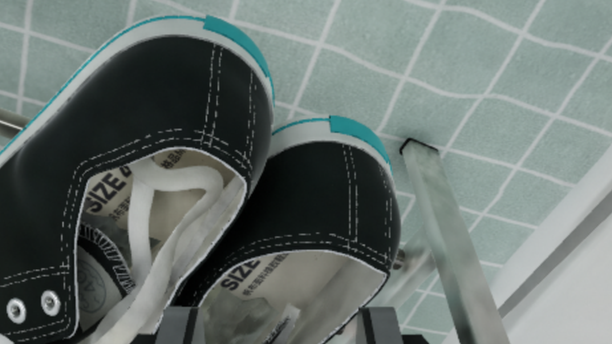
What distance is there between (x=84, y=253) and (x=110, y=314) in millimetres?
28

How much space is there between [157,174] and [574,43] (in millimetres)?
229

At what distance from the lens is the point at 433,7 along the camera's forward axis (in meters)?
0.312

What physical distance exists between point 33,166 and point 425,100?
0.207m

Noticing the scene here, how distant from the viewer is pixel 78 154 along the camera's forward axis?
0.675 feet

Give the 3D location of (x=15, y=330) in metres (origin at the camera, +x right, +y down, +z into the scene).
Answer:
(-0.110, 0.059, 0.235)

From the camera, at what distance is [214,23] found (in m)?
0.230

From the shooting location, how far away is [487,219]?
0.411 metres

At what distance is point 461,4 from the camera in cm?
31.2

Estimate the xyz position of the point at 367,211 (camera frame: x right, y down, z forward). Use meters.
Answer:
(0.021, 0.014, 0.220)

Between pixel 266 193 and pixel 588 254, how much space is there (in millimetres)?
316

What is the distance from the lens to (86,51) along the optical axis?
32.2 centimetres

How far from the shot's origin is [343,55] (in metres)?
0.330

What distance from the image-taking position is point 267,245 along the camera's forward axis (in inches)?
8.63

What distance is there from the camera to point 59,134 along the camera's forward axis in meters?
0.212

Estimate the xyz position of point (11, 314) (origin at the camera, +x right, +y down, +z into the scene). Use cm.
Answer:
(-11.0, 5.3, 23.4)
